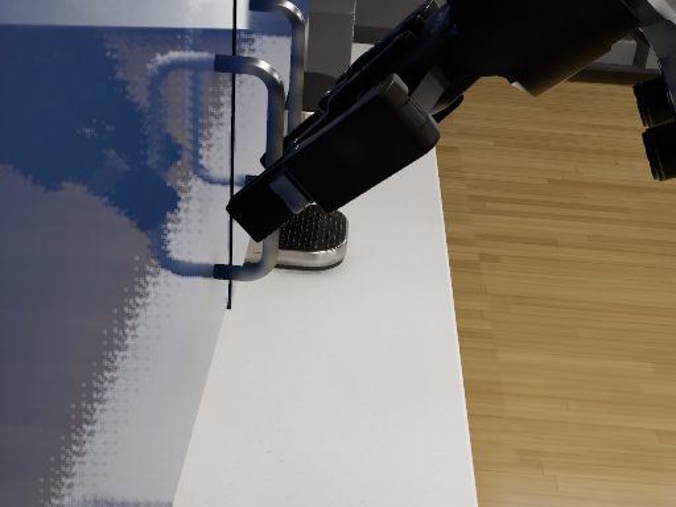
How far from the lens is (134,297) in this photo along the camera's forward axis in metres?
0.281

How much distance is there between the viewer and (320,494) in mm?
1210

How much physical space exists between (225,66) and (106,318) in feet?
0.591

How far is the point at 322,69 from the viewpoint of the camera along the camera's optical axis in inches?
89.73

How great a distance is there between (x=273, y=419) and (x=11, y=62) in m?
1.196

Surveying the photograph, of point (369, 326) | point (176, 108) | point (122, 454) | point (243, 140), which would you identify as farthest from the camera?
point (369, 326)

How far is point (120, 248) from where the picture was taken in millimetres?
259

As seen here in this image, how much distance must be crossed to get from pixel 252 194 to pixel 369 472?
91.3 cm

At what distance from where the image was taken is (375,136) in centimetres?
33.4

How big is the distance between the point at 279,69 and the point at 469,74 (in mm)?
397

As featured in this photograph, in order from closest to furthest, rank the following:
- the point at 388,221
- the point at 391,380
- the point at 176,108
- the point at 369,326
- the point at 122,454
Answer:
the point at 122,454, the point at 176,108, the point at 391,380, the point at 369,326, the point at 388,221

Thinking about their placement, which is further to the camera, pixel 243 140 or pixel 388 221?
pixel 388 221

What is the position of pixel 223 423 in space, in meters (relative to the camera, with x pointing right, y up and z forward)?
(-0.156, -0.232, 1.318)

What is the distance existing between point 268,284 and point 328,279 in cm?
10.6

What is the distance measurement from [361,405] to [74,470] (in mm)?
1157

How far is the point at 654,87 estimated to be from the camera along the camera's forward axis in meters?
0.397

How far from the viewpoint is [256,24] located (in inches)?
21.38

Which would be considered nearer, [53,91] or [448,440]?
[53,91]

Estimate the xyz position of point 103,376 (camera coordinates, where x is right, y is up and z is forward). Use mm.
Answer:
(-61, -32, 252)

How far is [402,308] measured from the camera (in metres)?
1.608

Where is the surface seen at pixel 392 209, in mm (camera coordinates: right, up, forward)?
(110, 89, 1933)

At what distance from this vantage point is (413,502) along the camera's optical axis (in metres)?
1.209

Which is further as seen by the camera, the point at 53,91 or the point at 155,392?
the point at 155,392
